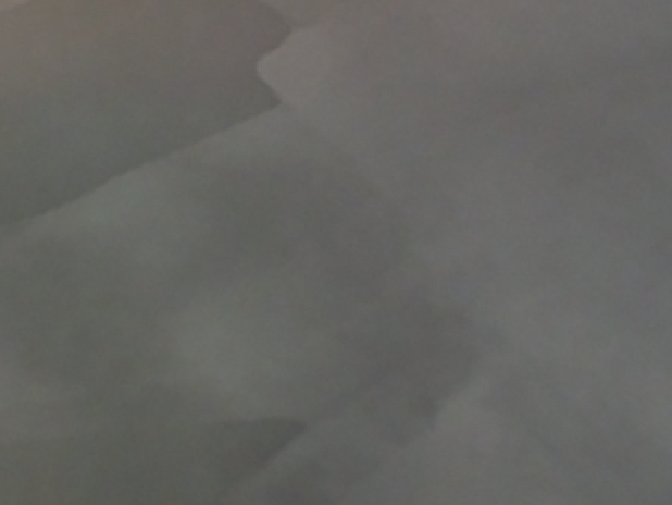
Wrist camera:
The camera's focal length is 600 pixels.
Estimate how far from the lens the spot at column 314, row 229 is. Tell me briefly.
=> About 27.7 cm from the camera.
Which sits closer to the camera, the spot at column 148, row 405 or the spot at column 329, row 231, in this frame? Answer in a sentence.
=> That would be the spot at column 148, row 405.
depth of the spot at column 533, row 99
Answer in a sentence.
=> I'd estimate 33.4 cm.
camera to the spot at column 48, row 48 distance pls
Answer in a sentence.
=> The camera is 30.5 cm from the spot at column 48, row 48.
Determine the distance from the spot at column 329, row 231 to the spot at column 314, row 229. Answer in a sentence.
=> It's about 0.7 cm.
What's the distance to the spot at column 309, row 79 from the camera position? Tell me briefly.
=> 32.0 cm, roughly.
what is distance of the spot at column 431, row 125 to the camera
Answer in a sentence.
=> It's roughly 31.7 cm from the lens.
